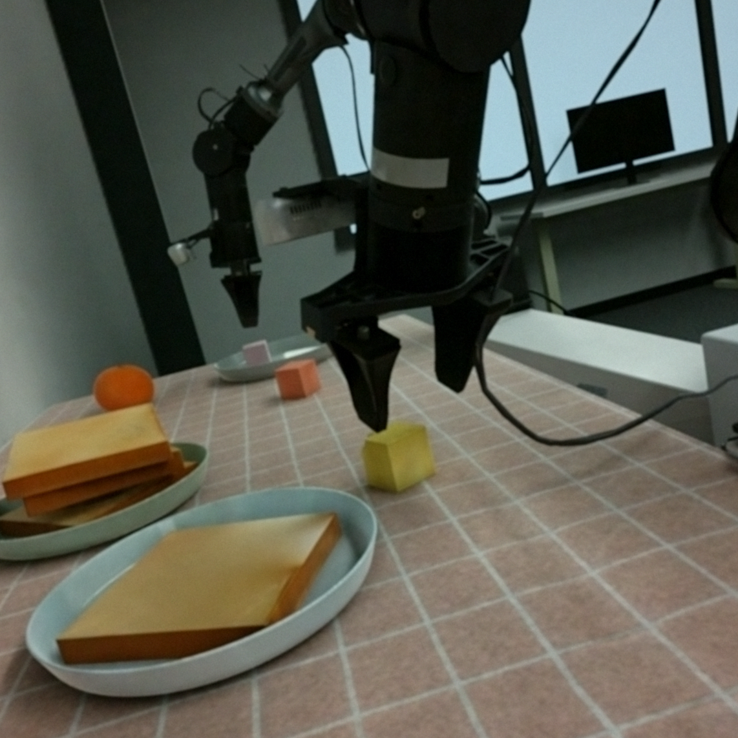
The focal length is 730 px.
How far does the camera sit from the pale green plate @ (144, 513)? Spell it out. fifty-one centimetres
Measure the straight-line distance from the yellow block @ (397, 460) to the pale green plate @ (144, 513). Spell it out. eighteen centimetres
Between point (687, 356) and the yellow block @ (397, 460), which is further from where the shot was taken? point (687, 356)
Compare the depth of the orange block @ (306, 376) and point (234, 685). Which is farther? the orange block @ (306, 376)
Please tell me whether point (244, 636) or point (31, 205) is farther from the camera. point (31, 205)
